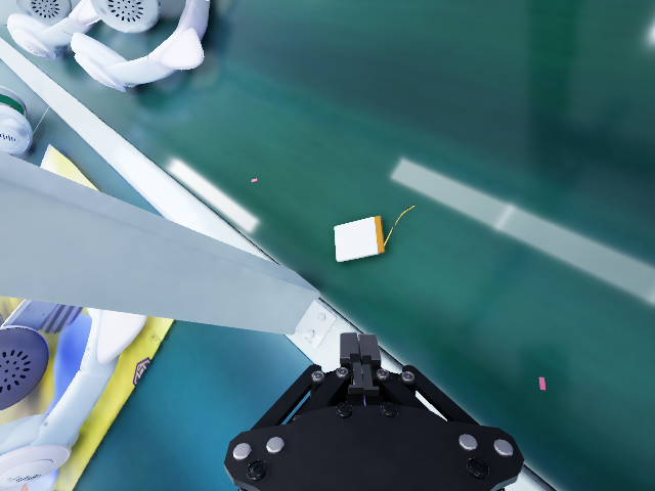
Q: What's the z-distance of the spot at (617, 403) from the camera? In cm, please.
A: 19.7 cm
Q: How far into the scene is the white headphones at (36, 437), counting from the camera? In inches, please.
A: 13.2 in
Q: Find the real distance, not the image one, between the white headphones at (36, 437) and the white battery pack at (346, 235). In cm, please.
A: 34.0 cm
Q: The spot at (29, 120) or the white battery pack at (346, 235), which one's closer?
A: The white battery pack at (346, 235)
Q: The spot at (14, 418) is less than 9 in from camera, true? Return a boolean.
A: False
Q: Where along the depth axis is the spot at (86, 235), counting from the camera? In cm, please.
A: 14.5 cm
